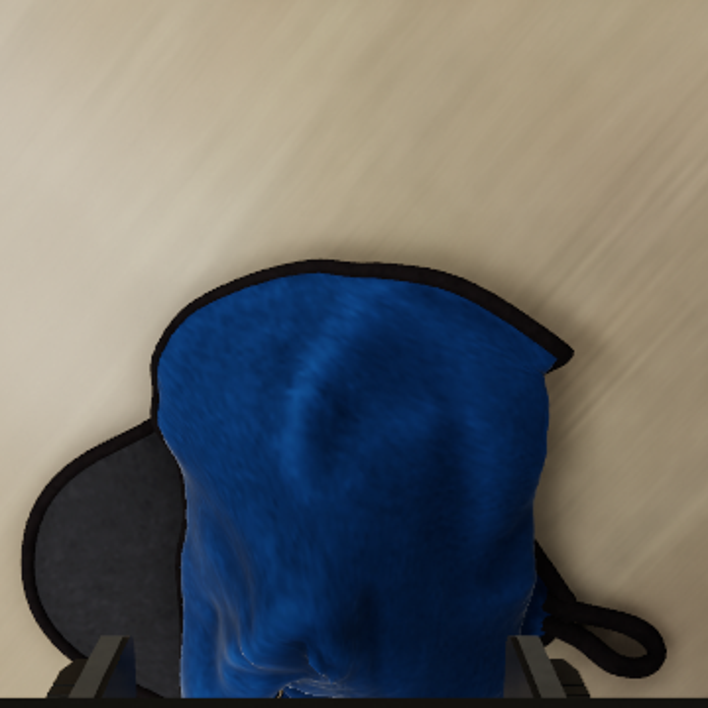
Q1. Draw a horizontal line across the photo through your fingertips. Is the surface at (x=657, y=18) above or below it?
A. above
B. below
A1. A

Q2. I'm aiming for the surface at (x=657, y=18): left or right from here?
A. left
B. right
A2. B

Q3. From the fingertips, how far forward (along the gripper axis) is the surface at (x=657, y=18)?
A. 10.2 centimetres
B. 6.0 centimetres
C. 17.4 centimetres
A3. A

